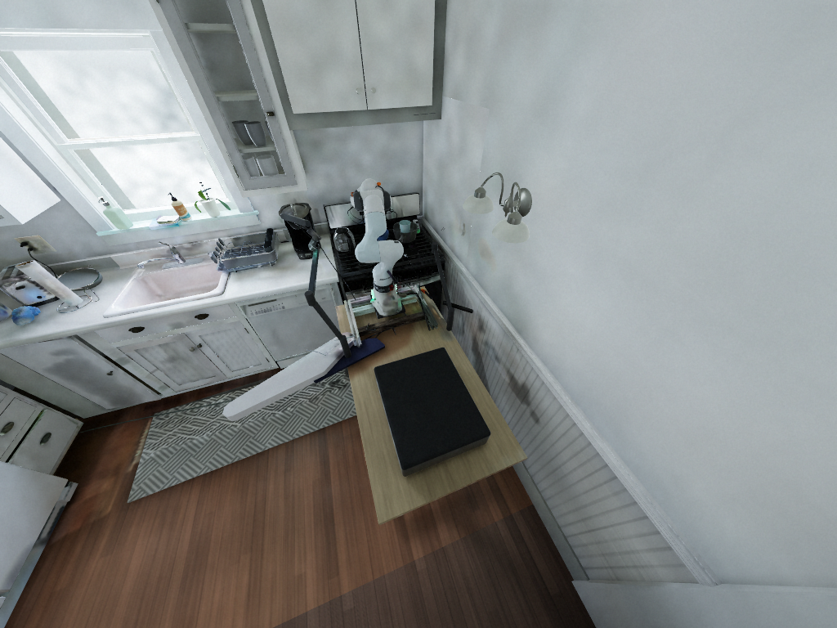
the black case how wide 1.2 ft
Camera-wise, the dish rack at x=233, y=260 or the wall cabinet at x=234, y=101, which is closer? The wall cabinet
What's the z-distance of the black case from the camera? 3.7 ft
